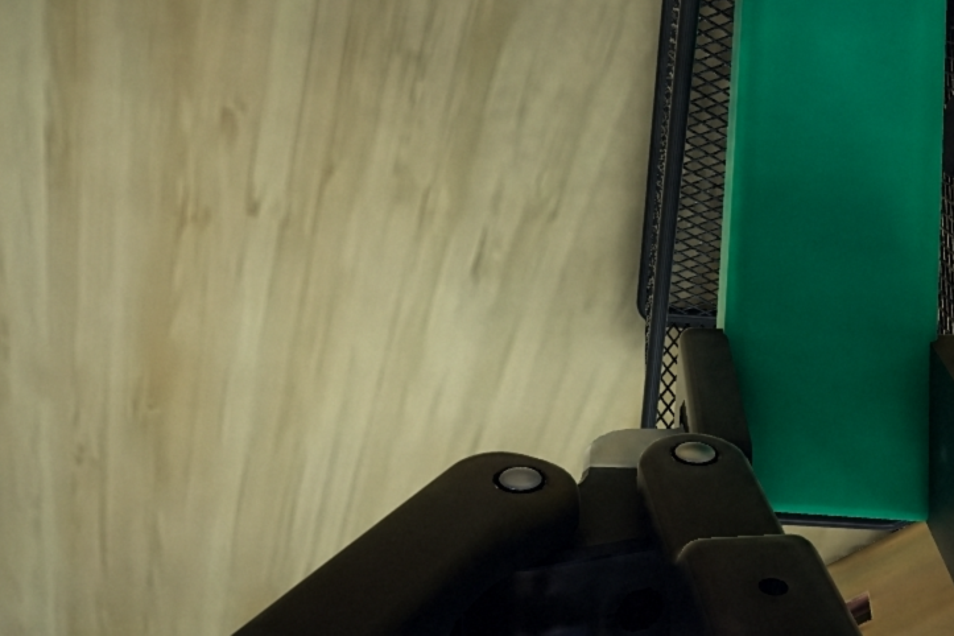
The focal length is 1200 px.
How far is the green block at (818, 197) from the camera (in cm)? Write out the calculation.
Physical size ≈ 3.0 cm
Edge pixels: (724, 193), (940, 204)
Size in pixels = √((940 − 724)² + (204 − 193)²) = 216 px
Depth = focal length × physical size / size in pixels = 1200 × 3.0 / 216 = 16.7 cm
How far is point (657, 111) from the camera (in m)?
0.254
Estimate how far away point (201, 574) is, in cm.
37.2
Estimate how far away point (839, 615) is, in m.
0.094
